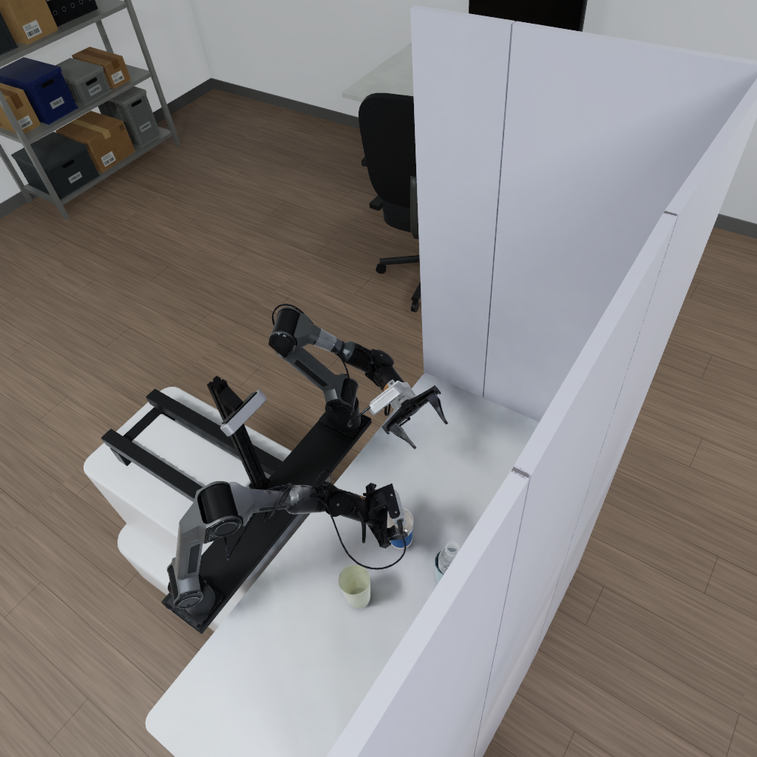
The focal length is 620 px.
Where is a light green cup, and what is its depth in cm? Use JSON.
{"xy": [350, 583], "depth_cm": 150.7}
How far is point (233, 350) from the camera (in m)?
3.15
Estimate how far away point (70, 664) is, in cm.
221.1
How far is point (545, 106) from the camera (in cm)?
115.4
